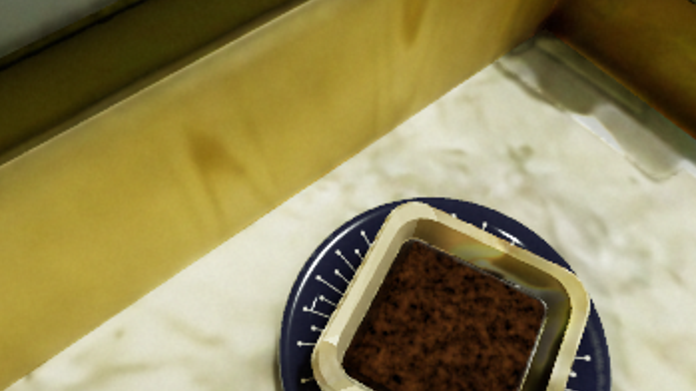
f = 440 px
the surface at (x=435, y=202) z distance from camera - 233 mm.
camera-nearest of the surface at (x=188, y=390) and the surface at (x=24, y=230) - The surface at (x=24, y=230).
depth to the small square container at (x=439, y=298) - 187 mm.
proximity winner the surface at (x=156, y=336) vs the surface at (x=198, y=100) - The surface at (x=198, y=100).
